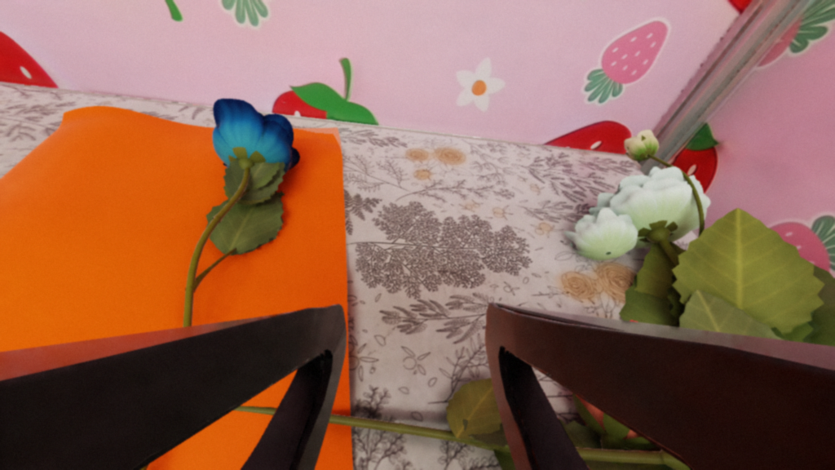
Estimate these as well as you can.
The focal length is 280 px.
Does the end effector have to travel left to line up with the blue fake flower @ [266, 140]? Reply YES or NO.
YES.
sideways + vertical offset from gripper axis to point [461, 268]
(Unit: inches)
1.5 inches to the right, then 1.2 inches down.
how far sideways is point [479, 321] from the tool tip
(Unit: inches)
1.8 inches to the right.
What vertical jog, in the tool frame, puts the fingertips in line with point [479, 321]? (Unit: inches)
2.3 inches down.
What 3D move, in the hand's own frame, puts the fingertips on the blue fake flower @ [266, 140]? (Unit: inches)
5.1 inches to the left, then 2.9 inches up, then 7.1 inches forward.
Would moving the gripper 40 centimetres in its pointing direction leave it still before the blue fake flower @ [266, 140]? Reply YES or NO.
NO.
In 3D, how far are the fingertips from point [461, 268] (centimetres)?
About 16.2 centimetres.
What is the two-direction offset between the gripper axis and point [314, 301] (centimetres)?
6.9 centimetres to the left, then 3.9 centimetres down.
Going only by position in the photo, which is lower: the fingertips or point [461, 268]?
The fingertips.
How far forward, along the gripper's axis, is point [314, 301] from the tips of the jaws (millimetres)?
About 107 millimetres.
